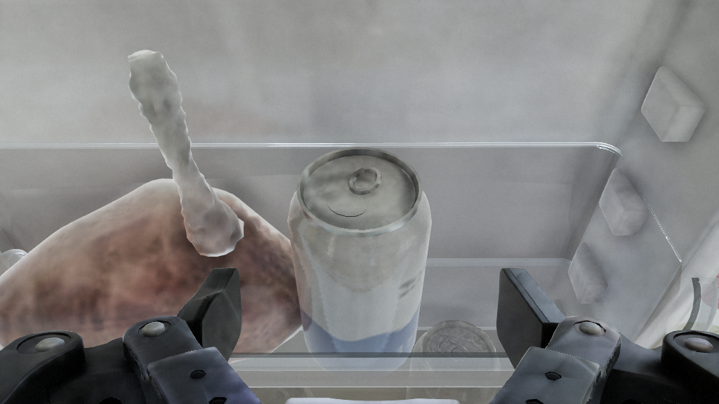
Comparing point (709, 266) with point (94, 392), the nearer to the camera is point (94, 392).
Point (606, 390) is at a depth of 4.0 in.
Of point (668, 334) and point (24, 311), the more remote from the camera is point (24, 311).
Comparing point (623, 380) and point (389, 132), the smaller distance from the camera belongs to point (623, 380).
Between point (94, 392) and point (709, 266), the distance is 9.6 in.
